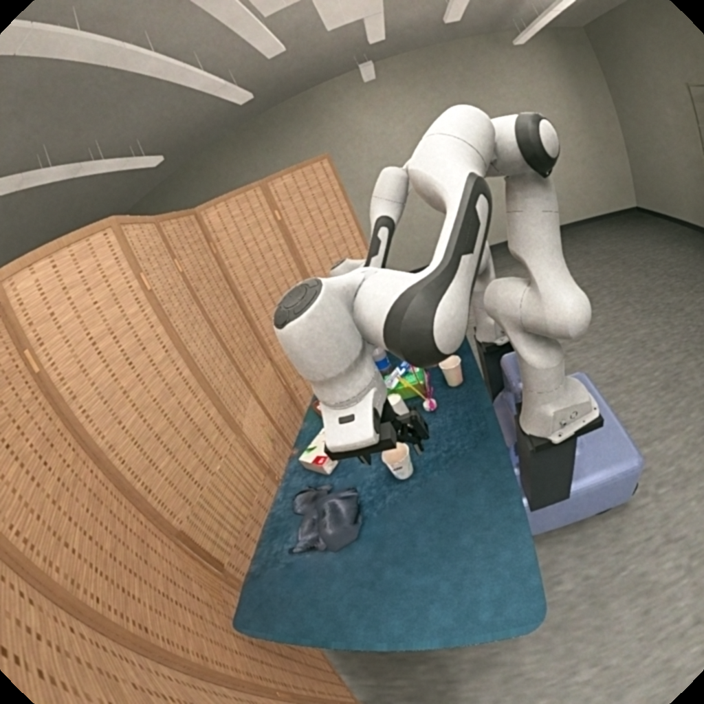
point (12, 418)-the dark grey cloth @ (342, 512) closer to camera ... point (12, 418)
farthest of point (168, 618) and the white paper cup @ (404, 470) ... white paper cup @ (404, 470)
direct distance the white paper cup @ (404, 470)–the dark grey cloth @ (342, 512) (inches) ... 8
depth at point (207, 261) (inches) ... 57
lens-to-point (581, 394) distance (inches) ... 26
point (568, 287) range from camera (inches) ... 20
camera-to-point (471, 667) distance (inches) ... 29
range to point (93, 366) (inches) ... 26
